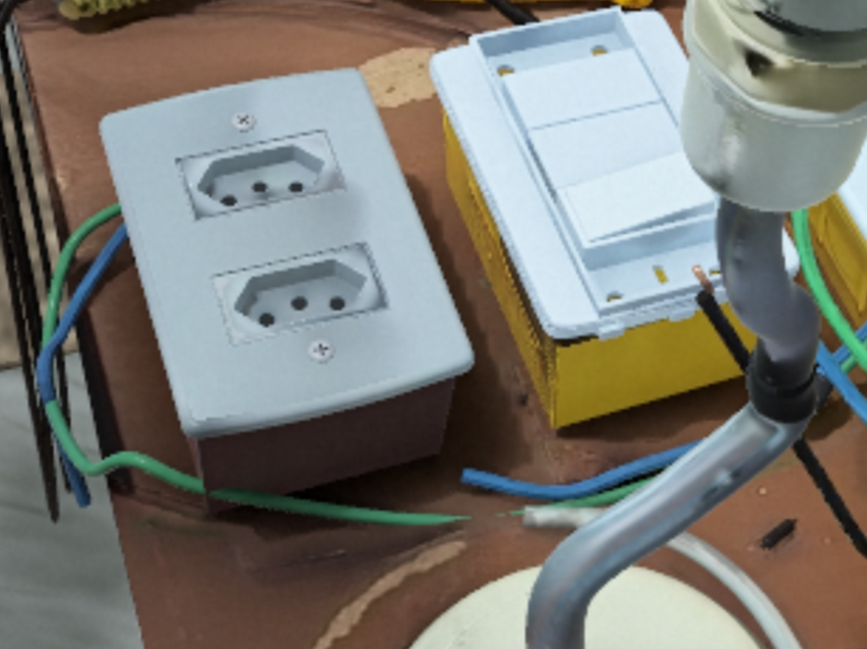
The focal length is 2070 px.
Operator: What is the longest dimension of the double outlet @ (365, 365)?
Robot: 12.0 cm
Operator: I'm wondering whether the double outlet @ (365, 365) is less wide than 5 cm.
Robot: no
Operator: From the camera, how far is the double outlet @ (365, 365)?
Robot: 55.3 cm
